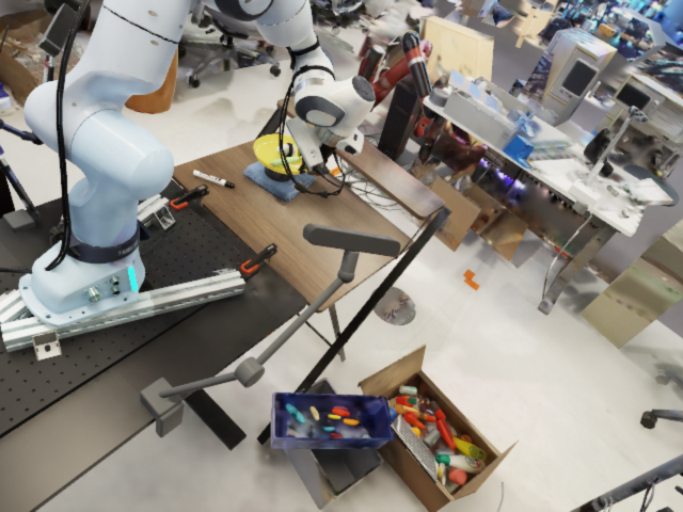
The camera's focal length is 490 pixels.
the blue towel at pixel (252, 173) z-depth: 1.5 m
proximity winner point (16, 428) vs point (429, 232): Point (16, 428)
real distance the blue towel at pixel (252, 173) to point (429, 232): 0.6 m
point (361, 162) camera depth: 1.5 m
